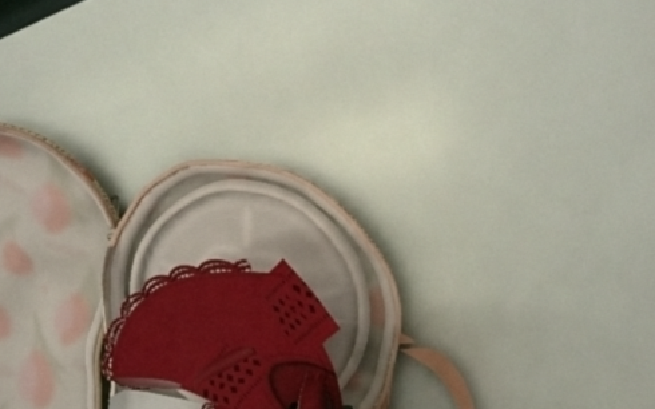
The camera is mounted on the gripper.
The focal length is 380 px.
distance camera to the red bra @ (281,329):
13.6 centimeters
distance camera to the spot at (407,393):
22.5 centimeters
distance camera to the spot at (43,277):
25.2 centimeters
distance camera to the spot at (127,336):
16.8 centimeters
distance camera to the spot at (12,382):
25.8 centimeters
